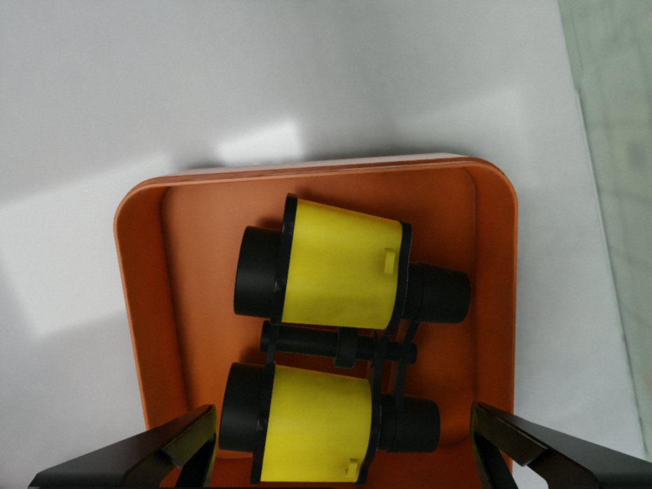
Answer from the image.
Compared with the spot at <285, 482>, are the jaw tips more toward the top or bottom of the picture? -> Top
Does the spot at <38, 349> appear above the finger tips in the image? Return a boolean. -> True
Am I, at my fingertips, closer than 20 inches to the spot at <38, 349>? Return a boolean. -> True
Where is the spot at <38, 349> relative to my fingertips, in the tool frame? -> 7.1 inches to the left, 0.7 inches down, 4.0 inches forward
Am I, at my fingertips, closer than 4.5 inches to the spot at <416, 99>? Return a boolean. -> False
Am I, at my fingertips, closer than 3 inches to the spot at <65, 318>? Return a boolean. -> False
